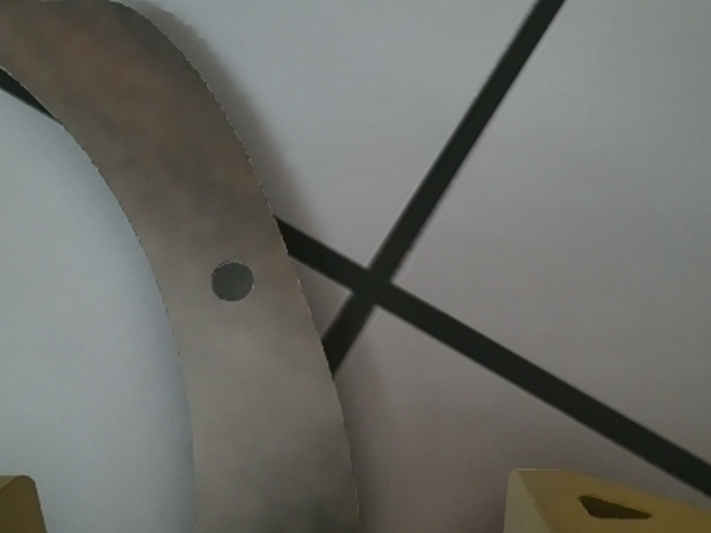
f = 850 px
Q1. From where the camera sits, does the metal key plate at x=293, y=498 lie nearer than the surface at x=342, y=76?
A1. Yes.

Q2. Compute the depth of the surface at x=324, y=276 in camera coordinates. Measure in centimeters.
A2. Around 12.6 centimeters.

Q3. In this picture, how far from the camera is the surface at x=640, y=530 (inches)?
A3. Around 2.7 inches.

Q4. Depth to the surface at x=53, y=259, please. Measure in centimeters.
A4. Around 12.9 centimeters.

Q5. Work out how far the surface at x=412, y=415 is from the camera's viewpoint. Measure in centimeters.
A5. Around 12.0 centimeters.

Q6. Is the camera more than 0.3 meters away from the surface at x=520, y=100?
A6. No.

